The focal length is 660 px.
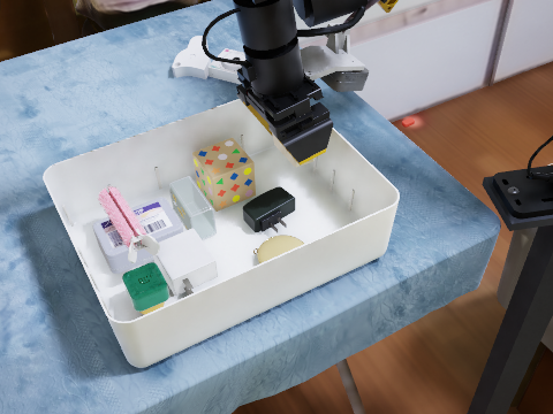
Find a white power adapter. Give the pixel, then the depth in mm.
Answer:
(186, 269), 694 mm

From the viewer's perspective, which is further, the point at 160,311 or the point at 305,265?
the point at 305,265

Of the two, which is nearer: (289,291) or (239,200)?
(289,291)

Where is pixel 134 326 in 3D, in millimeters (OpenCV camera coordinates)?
(-127, 106, 582)

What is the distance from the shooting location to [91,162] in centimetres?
75.2

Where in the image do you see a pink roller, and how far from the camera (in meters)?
(131, 234), 0.692 meters

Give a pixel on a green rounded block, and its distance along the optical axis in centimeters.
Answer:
(153, 284), 66.7 centimeters

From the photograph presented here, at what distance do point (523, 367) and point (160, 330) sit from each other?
0.67 meters

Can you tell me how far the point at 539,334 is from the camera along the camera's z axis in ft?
3.21

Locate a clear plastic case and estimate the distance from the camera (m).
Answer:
(197, 207), 0.736 m

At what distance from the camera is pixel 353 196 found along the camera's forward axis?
2.522 feet

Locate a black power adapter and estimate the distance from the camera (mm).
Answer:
[273,212], 763 mm

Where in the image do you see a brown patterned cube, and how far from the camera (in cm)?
[235, 174], 76.9 cm

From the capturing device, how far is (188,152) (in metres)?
0.81

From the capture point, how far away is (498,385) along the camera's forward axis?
1.07m

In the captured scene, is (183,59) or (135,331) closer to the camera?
(135,331)

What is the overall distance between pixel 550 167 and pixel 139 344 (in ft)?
1.74

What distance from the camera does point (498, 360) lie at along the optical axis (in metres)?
1.05

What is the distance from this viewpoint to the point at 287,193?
2.560ft

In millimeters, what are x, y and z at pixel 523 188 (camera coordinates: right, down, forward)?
(290, -22, 782)

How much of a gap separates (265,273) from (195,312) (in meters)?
0.08

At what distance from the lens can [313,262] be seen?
2.188 ft

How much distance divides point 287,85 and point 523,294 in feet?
1.61
